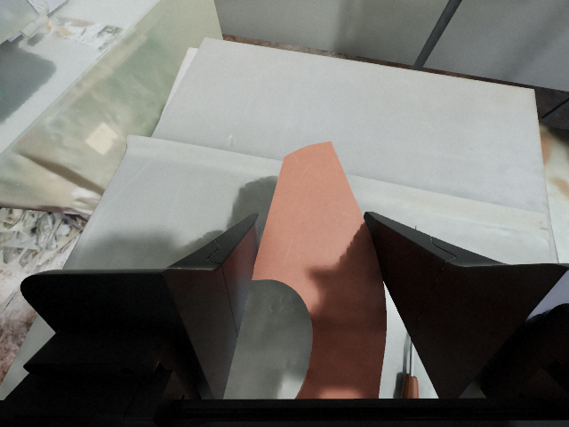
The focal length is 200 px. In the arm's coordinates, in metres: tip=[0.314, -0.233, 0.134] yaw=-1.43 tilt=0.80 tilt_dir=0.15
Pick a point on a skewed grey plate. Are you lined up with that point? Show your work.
Skewed grey plate: pixel (189, 58)
Where the gripper would land, going straight down: (302, 237)
Error right in the picture: about -0.120 m
Error up in the picture: about 0.210 m
Picture right, in the arm's axes = (cos(yaw), sin(yaw)) = (cos(-1.43), sin(-1.43)) = (0.140, -0.990)
Picture up, in the arm's axes = (-sin(yaw), cos(yaw)) = (0.990, 0.140)
Move = error right * picture right + error up * picture up = -0.120 * (0.140, -0.990) + 0.210 * (0.990, 0.140) = (0.191, 0.148) m
Target = tip + move = (0.314, -0.233) + (0.191, 0.148) = (0.505, -0.085) m
Distance to move = sqrt(0.191^2 + 0.148^2) = 0.242 m
Lined up (within 0.02 m)? 0.242 >= 0.02, so no
